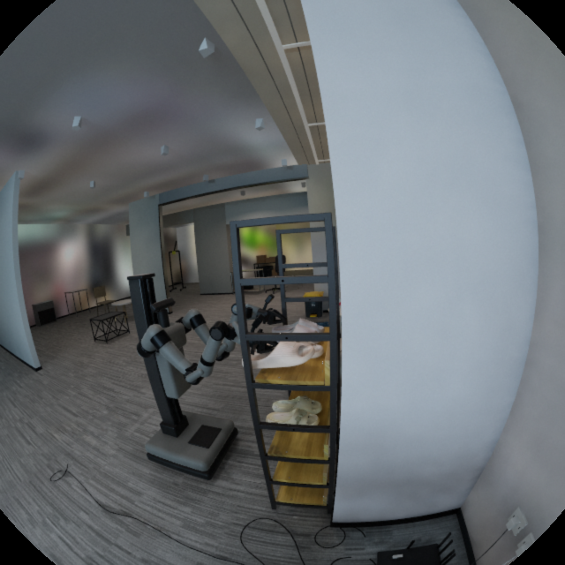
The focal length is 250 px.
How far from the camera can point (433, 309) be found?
1.886ft

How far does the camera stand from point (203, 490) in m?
1.036

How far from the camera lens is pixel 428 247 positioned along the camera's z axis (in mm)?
556

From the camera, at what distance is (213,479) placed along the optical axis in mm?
1129

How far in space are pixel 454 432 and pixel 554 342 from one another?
0.445 meters

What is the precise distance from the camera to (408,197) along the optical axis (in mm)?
549

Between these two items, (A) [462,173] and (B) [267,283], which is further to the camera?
(B) [267,283]

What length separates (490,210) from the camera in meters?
0.496

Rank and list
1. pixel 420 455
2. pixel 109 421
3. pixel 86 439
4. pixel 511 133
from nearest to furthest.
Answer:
pixel 511 133 < pixel 420 455 < pixel 86 439 < pixel 109 421

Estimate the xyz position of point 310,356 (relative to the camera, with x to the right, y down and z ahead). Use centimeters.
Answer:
(9.4, 25.0, 81.8)

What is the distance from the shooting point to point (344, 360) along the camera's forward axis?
0.647 metres

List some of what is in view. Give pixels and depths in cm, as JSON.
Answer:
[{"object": "shoe rack", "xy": [308, 478], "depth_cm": 86.9}]

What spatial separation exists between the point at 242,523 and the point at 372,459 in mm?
799

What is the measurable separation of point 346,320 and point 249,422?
1536 mm

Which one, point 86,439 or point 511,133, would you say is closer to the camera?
point 511,133

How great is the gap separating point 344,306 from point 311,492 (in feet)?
3.449

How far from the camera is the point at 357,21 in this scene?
0.467 meters

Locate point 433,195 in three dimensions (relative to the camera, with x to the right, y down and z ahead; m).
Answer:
(0.388, -0.223, 0.532)
